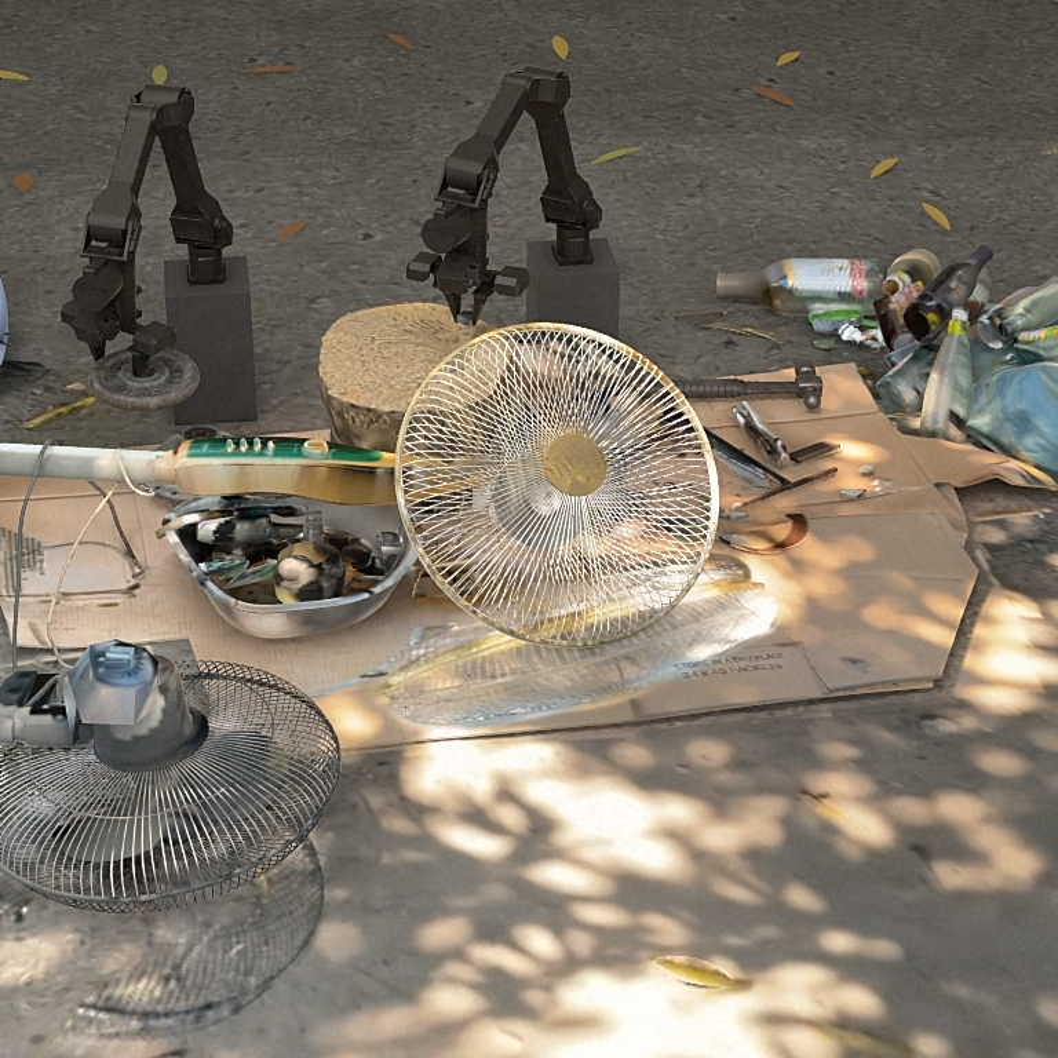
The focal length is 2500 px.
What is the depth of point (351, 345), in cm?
397.0
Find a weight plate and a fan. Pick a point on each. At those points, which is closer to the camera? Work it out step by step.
Weight plate: pixel (177, 374), depth ≈ 388.2 cm
Fan: pixel (150, 736), depth ≈ 315.2 cm
Comparison: 315.2 < 388.2
Closer: fan
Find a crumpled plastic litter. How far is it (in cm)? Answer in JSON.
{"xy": [830, 317], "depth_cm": 456.3}
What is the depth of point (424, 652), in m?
3.646
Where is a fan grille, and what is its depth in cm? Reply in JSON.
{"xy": [531, 507], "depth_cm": 373.1}
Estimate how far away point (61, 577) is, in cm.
367.7
